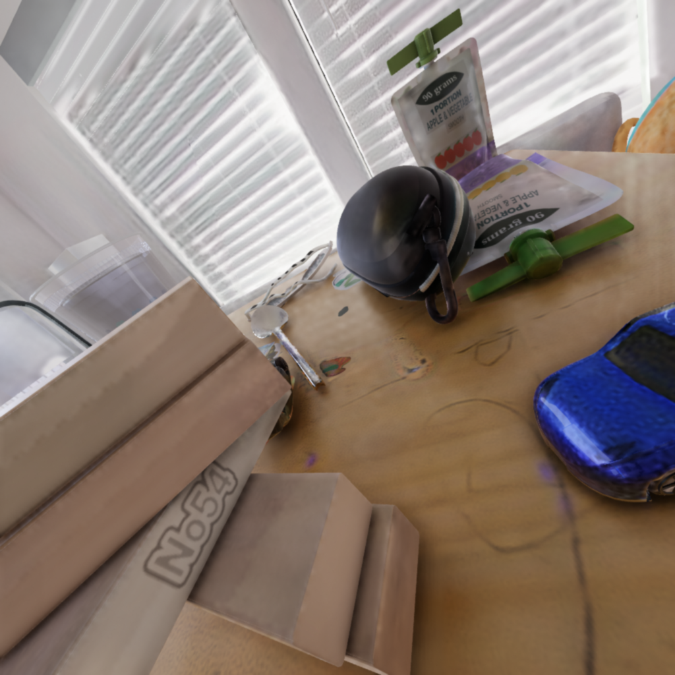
extra camera distance pixel x=323, y=293 compared to the black glasses case seen at x=428, y=221 (centimetres) = 15.7
extra camera distance pixel x=405, y=476 compared to the wooden block seen at x=272, y=561 (centimetres) = 4.7
extra camera distance pixel x=337, y=426 compared to pixel x=238, y=651 (centimetres) = 5.0
the black glasses case seen at x=428, y=221 distance from the wooden block seen at x=272, y=561 (centimetres) = 13.2
